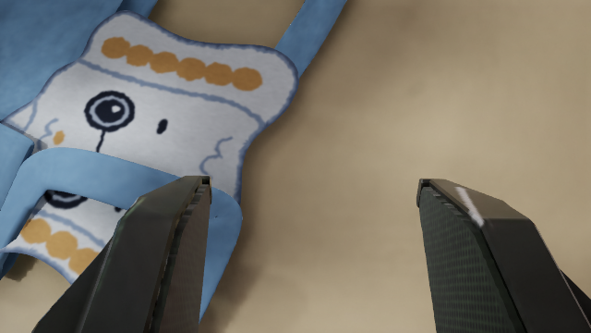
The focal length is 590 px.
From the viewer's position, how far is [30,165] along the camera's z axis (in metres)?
0.201

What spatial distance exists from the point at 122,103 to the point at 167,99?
1.7 cm

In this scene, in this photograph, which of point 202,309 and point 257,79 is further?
point 257,79

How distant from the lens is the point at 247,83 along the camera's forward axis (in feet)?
0.690

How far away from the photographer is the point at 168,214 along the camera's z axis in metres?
0.079

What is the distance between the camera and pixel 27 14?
0.237 meters

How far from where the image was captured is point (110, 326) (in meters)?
0.061

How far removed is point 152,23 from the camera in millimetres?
224

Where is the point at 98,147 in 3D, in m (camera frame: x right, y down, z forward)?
(-0.068, -0.007, 0.206)

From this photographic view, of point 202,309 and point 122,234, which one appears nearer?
point 122,234

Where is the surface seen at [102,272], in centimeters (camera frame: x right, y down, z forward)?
(-2.2, 1.2, 6.8)

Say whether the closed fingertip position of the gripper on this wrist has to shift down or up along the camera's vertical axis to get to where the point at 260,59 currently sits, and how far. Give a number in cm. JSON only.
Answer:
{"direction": "up", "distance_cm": 4.3}

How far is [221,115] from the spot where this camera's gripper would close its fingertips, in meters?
0.103

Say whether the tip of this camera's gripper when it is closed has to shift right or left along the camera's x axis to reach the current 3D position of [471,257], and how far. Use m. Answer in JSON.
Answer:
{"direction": "right", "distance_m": 0.019}

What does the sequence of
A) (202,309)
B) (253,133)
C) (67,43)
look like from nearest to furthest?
(202,309) → (253,133) → (67,43)

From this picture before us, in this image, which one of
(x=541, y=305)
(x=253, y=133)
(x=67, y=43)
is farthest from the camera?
(x=67, y=43)

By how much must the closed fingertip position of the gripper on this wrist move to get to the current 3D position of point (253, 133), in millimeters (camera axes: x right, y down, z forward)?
(-18, -16, 93)

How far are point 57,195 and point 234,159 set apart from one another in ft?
0.200

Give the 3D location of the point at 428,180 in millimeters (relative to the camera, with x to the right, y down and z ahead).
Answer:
(24, 3, 106)

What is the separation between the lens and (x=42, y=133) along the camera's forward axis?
21.1 cm

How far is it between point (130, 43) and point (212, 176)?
6.4 cm

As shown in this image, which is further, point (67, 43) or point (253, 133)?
point (67, 43)

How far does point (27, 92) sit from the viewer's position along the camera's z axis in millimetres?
220

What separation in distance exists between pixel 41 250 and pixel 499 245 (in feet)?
0.532

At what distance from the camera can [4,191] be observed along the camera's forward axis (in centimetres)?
20.0

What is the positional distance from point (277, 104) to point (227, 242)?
54 mm
